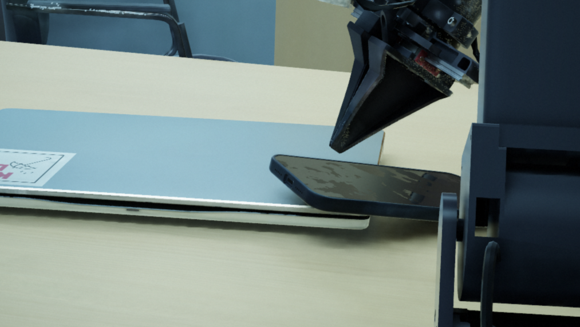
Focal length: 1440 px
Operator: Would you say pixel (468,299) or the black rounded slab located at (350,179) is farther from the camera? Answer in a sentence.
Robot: Comparing pixel (468,299) with the black rounded slab located at (350,179), the object at greater depth is the black rounded slab located at (350,179).
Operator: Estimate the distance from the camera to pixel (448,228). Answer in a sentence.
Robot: Seen from the camera, pixel (448,228) lies at a depth of 23.8 inches.
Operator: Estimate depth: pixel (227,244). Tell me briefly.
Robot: The depth of pixel (227,244) is 37.4 inches.
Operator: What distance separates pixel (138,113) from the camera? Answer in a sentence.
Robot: From where the picture was taken, pixel (138,113) is about 51.4 inches away.
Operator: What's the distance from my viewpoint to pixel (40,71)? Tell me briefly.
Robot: Pixel (40,71) lies at roughly 57.9 inches from the camera.
